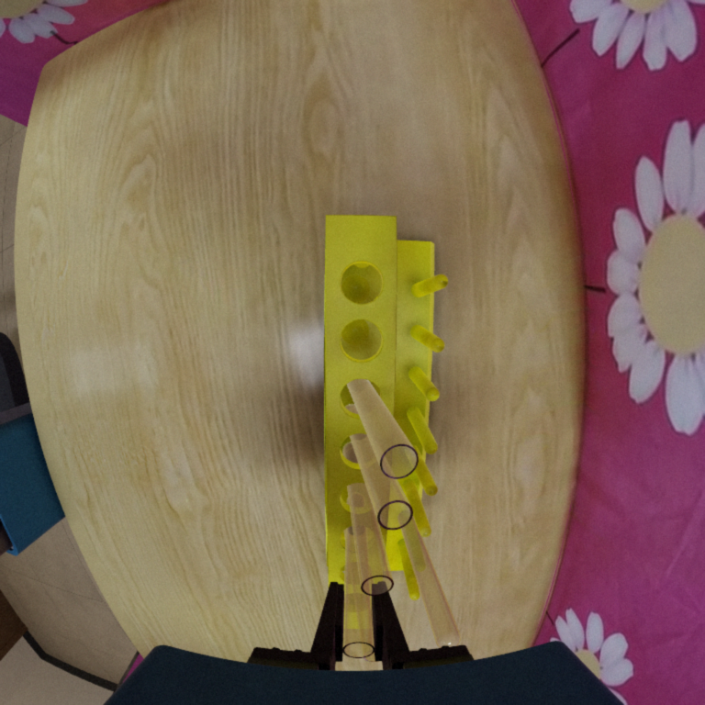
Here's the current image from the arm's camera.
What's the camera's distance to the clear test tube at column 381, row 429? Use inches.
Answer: 5.5 in from the camera.
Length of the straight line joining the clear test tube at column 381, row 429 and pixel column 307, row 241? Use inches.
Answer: Just about 7.1 in.
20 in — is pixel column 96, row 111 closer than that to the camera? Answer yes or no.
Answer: yes
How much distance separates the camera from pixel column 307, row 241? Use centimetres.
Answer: I'd estimate 26.7 cm.
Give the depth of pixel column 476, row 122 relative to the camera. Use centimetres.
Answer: It's about 25.1 cm away.
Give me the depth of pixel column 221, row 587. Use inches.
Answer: 12.4 in or so.
